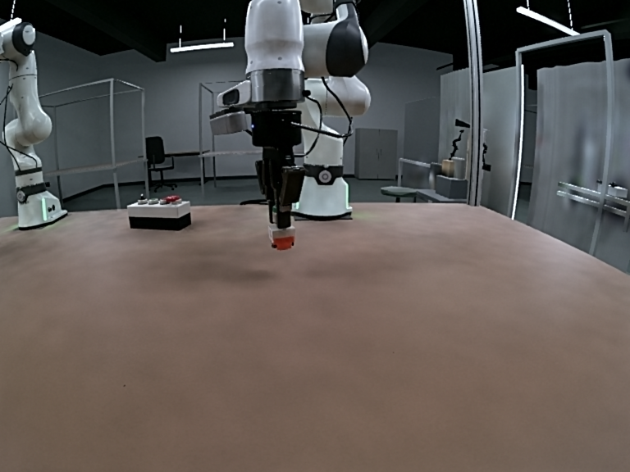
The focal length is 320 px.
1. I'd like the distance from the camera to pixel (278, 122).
Somewhere near 422 millimetres.
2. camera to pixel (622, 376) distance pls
Depth: 234 millimetres.
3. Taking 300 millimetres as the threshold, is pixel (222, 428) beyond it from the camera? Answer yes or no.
No
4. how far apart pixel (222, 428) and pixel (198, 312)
Roughly 212 millimetres in a straight line.
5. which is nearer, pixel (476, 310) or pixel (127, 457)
Pixel (127, 457), I think.
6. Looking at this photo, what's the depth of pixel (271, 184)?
465 millimetres, roughly.
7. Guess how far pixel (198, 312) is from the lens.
Approximately 421 millimetres.
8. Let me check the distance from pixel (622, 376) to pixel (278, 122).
roughly 568 millimetres
